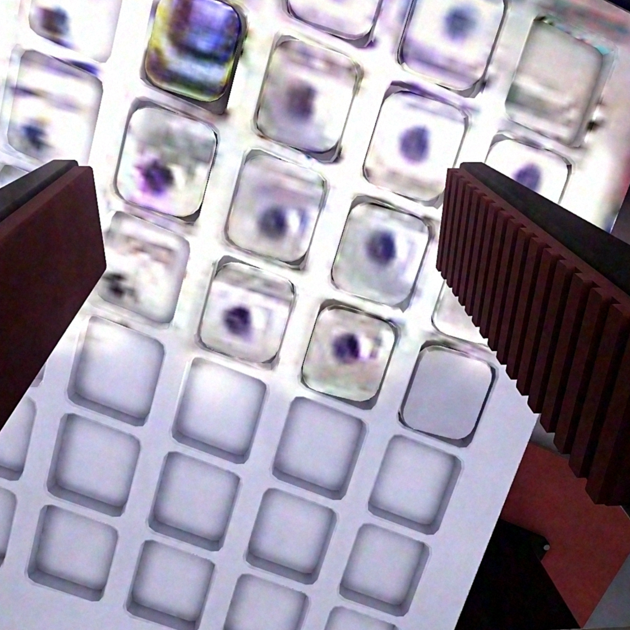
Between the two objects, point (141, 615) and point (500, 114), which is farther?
point (141, 615)

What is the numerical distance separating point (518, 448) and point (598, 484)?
303mm

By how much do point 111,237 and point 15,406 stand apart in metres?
0.259

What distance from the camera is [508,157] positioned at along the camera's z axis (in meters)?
0.307

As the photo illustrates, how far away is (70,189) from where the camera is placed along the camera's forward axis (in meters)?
0.098

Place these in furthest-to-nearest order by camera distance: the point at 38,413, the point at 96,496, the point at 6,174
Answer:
the point at 96,496
the point at 38,413
the point at 6,174

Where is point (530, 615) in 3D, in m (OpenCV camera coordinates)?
(0.281, 0.391, 0.774)

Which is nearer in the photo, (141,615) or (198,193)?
(198,193)

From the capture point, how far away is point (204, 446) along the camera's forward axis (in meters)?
0.346

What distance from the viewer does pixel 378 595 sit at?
0.379 meters

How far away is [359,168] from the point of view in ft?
1.002

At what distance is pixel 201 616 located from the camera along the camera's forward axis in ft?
1.218

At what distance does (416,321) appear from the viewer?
1.070ft

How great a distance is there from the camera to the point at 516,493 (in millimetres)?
966

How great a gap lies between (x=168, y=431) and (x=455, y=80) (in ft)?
0.807

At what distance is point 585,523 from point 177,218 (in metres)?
0.934

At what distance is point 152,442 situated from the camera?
13.27 inches

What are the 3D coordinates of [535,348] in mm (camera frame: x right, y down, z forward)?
(30, 4, 79)

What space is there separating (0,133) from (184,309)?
0.427 feet

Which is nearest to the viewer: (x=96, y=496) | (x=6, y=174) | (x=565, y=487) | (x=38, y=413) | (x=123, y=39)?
(x=123, y=39)

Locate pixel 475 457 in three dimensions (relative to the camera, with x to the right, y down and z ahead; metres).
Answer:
(0.094, 0.084, 0.347)

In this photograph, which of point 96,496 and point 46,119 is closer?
point 46,119

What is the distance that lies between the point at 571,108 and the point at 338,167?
0.429 feet
